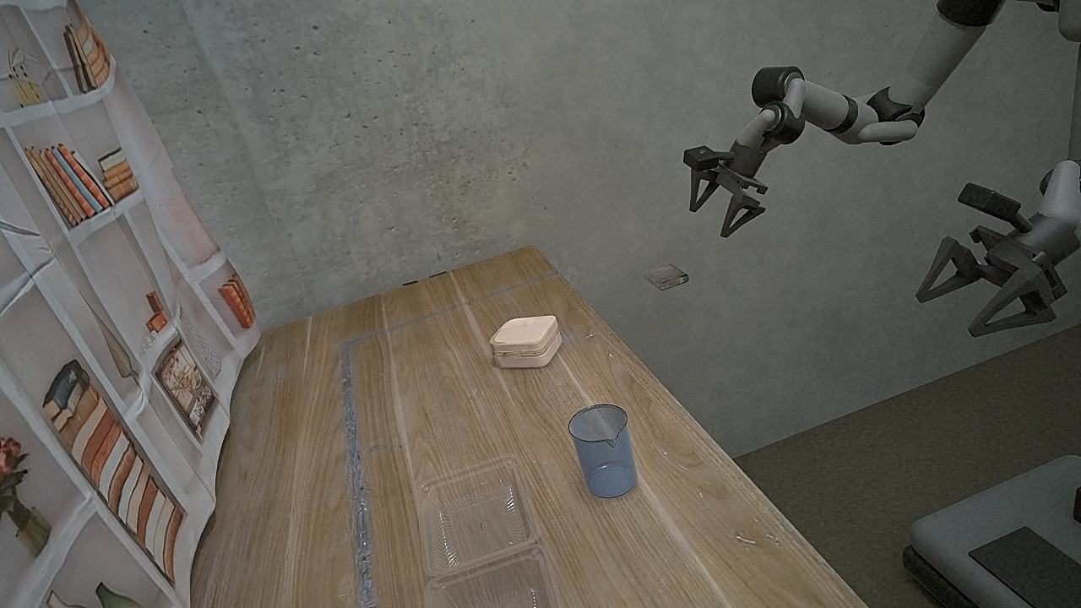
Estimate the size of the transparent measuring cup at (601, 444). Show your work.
True size ≈ 11.4 cm
Opposite edges: (594, 405), (611, 499)
Size in the image = √((611 − 594)² + (499 − 405)²) = 96 px
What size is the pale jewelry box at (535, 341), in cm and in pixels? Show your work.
True size ≈ 12.7 cm
Opposite edges: (490, 346), (561, 339)
Size in the image = √((561 − 490)² + (346 − 339)²) = 71 px
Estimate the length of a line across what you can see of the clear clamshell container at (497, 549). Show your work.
True size ≈ 14.5 cm
Opposite edges: (419, 540), (541, 530)
Size in the image = √((541 − 419)² + (540 − 530)²) = 122 px
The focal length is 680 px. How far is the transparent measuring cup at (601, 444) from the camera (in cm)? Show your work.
Depth = focal length × true size / size in the image = 680 × 11.4 / 96 = 80.8 cm
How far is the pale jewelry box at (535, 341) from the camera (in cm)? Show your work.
Depth = focal length × true size / size in the image = 680 × 12.7 / 71 = 121.6 cm
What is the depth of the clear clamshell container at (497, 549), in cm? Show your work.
Depth = focal length × true size / size in the image = 680 × 14.5 / 122 = 80.8 cm
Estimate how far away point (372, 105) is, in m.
1.489
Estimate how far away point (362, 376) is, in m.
1.277
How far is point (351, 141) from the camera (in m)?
1.504
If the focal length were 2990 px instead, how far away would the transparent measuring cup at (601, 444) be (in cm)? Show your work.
Depth = focal length × true size / size in the image = 2990 × 11.4 / 96 = 355.1 cm
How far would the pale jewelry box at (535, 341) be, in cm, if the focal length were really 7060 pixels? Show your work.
Depth = focal length × true size / size in the image = 7060 × 12.7 / 71 = 1262.8 cm
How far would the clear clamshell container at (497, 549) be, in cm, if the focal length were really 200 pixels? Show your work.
Depth = focal length × true size / size in the image = 200 × 14.5 / 122 = 23.8 cm
